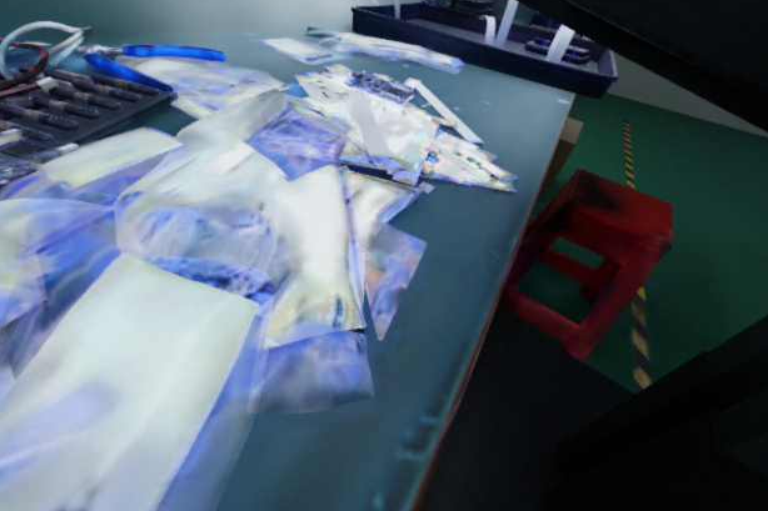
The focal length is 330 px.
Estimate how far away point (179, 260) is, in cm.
13.3
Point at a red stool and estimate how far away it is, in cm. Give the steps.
Pixel: (618, 209)
Edge pixels: (533, 325), (635, 190)
Size in the image = √((635 - 533)² + (325 - 190)²) = 169 px
True size ≈ 51.0 cm
Distance = focal length × true size / size in the image = 330 × 51.0 / 169 = 99.6 cm
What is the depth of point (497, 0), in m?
0.96
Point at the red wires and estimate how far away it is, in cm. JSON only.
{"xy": [48, 84], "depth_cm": 20.9}
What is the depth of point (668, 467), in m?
0.37
